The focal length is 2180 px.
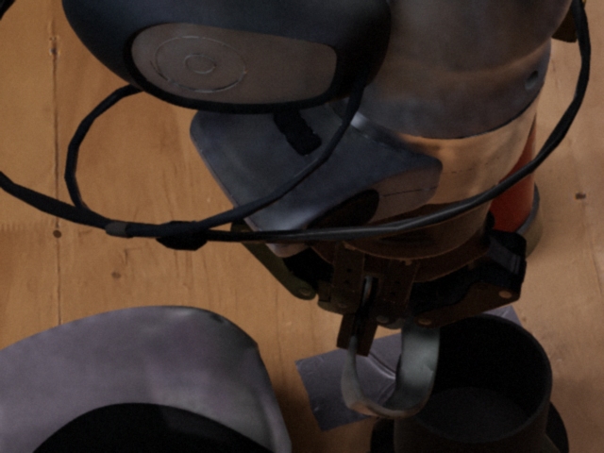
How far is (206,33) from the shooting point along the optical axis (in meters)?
0.712

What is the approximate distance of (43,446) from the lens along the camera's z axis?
1.089 meters

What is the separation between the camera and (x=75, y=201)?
81.5 cm

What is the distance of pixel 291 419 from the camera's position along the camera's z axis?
3.844 feet

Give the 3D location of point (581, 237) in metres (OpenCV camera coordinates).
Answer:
(0.159, 0.006, 1.238)

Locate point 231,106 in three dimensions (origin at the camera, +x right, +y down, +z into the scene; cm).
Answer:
(-2.4, -4.1, 74.6)

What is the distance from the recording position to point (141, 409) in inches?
43.13

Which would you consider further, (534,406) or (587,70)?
(534,406)

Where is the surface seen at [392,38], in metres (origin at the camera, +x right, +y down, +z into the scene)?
(0.030, -0.064, 0.737)

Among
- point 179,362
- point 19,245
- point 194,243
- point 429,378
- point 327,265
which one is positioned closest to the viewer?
point 194,243

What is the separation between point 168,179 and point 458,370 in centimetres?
22.6

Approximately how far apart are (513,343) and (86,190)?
0.955ft

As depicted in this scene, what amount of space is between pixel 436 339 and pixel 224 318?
0.459 feet

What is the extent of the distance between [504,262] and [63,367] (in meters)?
0.283

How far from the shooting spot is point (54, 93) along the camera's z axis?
4.353 feet

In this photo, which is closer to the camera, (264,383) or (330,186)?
(330,186)

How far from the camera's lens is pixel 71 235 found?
1258 millimetres

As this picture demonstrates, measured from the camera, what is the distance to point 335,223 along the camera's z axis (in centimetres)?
80.0

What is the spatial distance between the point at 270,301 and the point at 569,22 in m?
0.385

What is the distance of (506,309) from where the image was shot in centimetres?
120.9

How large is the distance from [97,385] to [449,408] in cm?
19.5

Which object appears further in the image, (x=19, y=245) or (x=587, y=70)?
(x=19, y=245)

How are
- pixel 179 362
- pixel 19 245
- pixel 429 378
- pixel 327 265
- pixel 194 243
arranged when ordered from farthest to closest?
pixel 19 245 > pixel 179 362 > pixel 429 378 > pixel 327 265 > pixel 194 243
